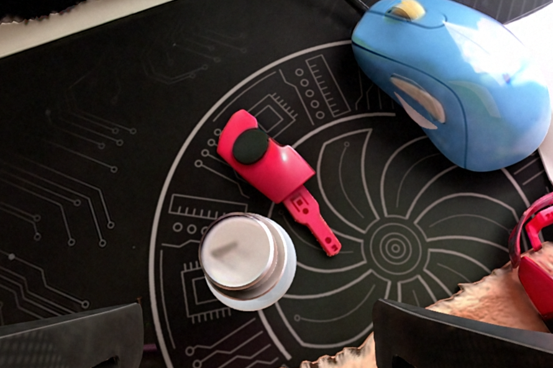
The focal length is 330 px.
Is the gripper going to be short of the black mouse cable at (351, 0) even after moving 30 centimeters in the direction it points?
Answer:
No.
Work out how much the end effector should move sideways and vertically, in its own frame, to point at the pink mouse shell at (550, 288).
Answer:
Move the gripper 12.8 centimeters right and 1.8 centimeters down.
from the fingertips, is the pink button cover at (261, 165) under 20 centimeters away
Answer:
Yes.
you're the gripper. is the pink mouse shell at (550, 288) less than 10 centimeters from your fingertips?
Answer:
No.
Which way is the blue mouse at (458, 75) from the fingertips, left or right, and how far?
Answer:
About 9.1 centimeters right, I think.
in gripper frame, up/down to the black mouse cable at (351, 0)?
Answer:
Move 12.7 centimeters up.
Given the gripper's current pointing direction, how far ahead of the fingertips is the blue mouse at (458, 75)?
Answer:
Still 8.1 centimeters.
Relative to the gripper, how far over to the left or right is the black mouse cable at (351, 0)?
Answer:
5.2 centimeters right, roughly.
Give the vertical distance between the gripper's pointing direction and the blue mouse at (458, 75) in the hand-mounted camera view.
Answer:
7.6 centimeters up relative to the gripper axis.
